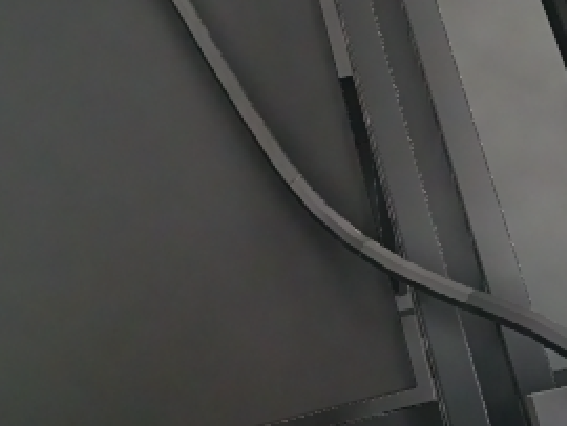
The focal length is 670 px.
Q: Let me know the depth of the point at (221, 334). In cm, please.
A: 21.3
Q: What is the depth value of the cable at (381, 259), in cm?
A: 18.3
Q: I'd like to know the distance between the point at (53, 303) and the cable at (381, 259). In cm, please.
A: 11.0
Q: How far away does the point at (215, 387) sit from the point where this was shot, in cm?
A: 20.9
